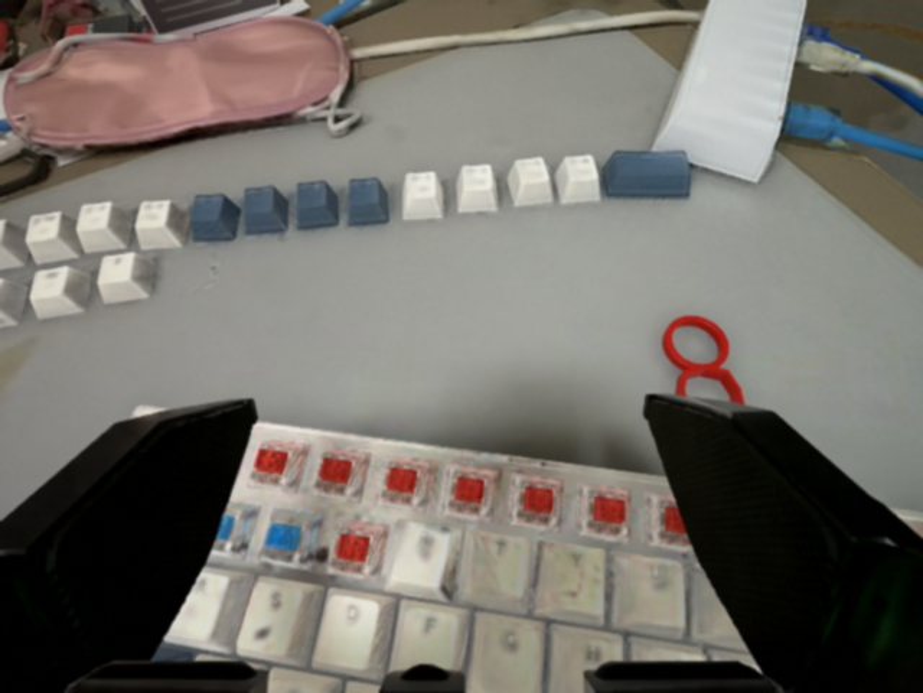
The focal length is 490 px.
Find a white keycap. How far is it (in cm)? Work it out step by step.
Position in the image: (424, 552)
Opposite edges: (418, 597), (429, 522)
Apparent span = sqrt((429 - 418)^2 + (597 - 522)^2) = 76 px
Physical span: about 1.9 cm
Distance from the camera = focal length * physical span / apparent span = 490 * 1.9 / 76 = 12.2 cm
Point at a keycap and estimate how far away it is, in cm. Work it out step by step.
Position in the image: (157, 223)
Opposite edges: (161, 200), (163, 248)
Apparent span = sqrt((163 - 161)^2 + (248 - 200)^2) = 48 px
Physical span: about 2.0 cm
Distance from the camera = focal length * physical span / apparent span = 490 * 2.0 / 48 = 20.4 cm
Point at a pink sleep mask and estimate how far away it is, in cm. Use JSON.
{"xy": [188, 75], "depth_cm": 24.8}
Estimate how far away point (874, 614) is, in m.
0.053
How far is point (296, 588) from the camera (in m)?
0.121
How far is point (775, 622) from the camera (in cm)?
6.2
